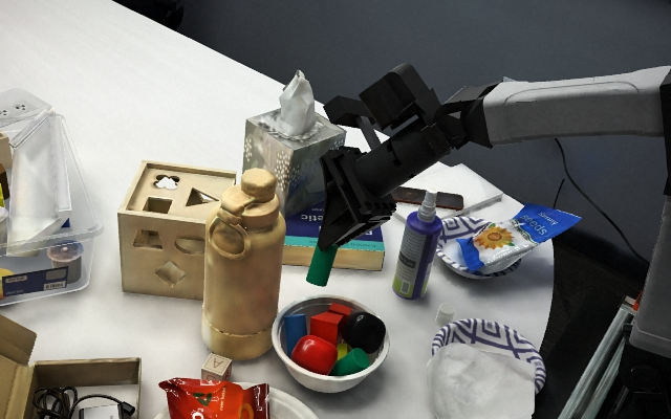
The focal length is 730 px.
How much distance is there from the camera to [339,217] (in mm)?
910

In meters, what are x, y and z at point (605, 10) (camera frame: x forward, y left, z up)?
(2.207, -0.815, 0.600)

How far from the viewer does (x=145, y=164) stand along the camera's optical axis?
1066 mm

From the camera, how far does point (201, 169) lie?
1.076 m

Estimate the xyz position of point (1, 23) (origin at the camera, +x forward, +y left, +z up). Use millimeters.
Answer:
(1730, 790, 440)

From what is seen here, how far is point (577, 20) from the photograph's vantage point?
227.1 centimetres

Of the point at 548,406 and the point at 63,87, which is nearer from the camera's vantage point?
the point at 548,406

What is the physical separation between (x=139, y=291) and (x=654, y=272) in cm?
67.4

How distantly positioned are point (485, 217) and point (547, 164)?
51.96 inches

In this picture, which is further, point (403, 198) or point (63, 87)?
point (63, 87)

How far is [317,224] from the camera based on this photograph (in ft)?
3.813

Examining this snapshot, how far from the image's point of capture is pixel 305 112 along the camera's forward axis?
43.73 inches

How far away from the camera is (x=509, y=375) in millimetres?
945

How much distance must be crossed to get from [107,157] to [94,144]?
0.054m

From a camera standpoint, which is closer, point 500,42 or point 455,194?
point 455,194

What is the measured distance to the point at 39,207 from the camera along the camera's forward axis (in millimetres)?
1055

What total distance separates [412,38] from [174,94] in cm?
133.6
